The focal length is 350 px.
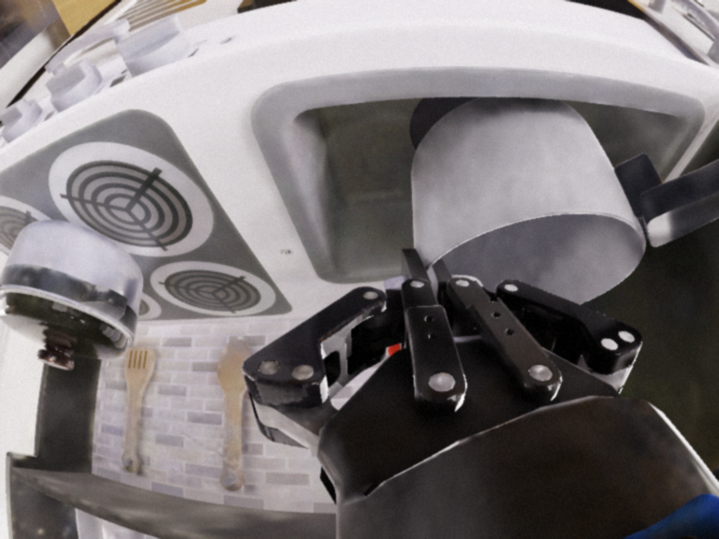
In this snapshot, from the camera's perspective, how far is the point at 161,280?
27.1cm

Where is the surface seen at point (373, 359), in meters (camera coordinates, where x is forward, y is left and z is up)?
(0.124, -0.005, -0.033)

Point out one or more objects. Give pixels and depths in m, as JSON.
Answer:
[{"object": "wooden spatula", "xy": [133, 368], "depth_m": 0.339}, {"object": "stove knob", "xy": [152, 49], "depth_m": 0.137}, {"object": "black lid", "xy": [38, 323], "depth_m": 0.155}, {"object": "wooden spoon", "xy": [232, 428], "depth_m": 0.301}]

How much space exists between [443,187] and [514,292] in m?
0.056

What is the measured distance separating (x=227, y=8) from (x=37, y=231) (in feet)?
0.684

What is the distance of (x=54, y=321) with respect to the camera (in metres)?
0.158

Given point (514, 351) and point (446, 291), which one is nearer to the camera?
point (514, 351)

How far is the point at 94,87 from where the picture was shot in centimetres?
15.2

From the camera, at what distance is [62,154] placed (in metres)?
0.135

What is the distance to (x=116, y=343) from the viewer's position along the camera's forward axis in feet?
0.665

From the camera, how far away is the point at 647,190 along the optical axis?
111 millimetres

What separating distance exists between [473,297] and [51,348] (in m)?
0.273

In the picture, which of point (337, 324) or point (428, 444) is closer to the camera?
point (428, 444)

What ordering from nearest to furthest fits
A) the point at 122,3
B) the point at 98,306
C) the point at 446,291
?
the point at 446,291
the point at 98,306
the point at 122,3

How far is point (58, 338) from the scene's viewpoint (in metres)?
0.174

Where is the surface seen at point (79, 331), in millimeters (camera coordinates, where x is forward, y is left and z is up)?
(172, 180, -40)

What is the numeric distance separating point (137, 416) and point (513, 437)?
16.13 inches

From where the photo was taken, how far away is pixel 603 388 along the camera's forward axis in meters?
0.074
